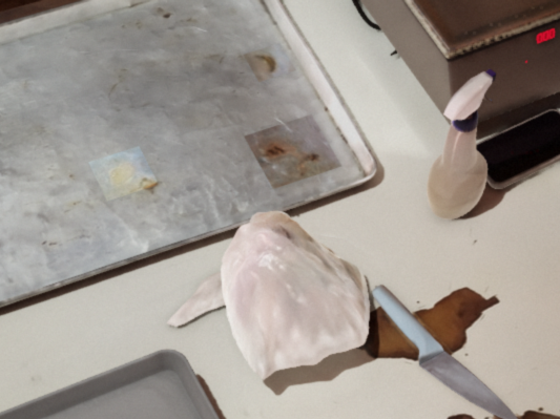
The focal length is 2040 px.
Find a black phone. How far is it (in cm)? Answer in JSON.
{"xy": [546, 144], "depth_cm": 272.8}
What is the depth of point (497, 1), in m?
2.690
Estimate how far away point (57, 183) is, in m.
2.688
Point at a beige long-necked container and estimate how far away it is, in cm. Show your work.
Pixel: (464, 181)
Endpoints: (430, 167), (486, 178)
Span in pixels = sqrt((486 - 430)**2 + (178 - 167)**2) = 57 px
Physical span ~ 7.3 cm
Depth = focal length * physical span / span in pixels = 2040 * 7.3 / 57 = 261.3 cm
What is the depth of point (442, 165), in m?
2.611
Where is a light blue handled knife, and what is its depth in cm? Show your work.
Pixel: (426, 341)
Endpoints: (428, 372), (448, 352)
Span in pixels = sqrt((448 - 428)**2 + (372 - 352)**2) = 28 px
Physical span ~ 3.6 cm
Depth = focal length * physical span / span in pixels = 2040 * 3.6 / 28 = 262.3 cm
